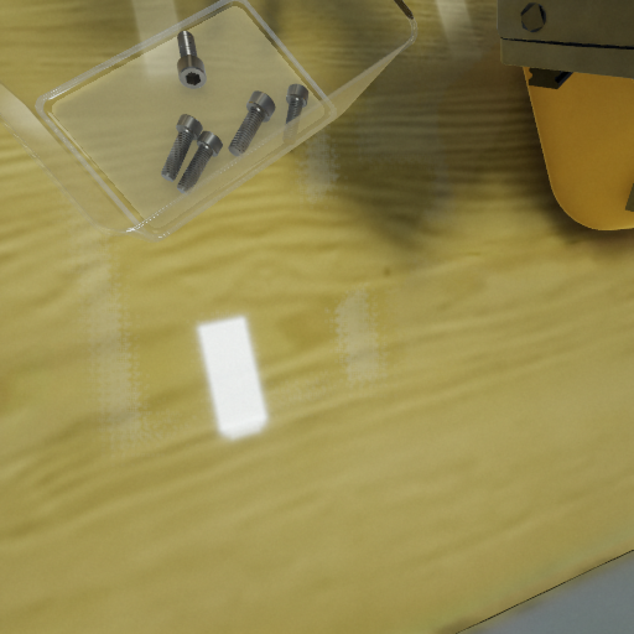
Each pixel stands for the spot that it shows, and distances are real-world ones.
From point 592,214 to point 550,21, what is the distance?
0.514 feet

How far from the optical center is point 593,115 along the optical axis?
0.582 feet

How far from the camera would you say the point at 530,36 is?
0.269 ft

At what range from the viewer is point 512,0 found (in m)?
0.080

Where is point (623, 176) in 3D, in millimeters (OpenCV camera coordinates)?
(137, -63, 173)

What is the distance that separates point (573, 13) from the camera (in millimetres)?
73

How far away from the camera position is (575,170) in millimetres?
193

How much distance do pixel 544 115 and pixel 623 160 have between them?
0.057m

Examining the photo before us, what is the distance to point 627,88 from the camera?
6.28 inches

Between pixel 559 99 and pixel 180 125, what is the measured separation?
187mm

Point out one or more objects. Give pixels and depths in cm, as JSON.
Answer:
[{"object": "dark grey bolt", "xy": [188, 53], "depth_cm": 16.8}]

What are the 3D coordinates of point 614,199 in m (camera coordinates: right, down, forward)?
(0.142, -0.056, 0.184)

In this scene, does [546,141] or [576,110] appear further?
[546,141]

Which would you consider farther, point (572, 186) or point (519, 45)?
point (572, 186)

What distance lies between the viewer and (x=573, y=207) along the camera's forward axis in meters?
0.205

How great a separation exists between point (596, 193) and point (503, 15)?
0.144 metres

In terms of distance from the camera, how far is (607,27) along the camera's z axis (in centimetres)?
7.1
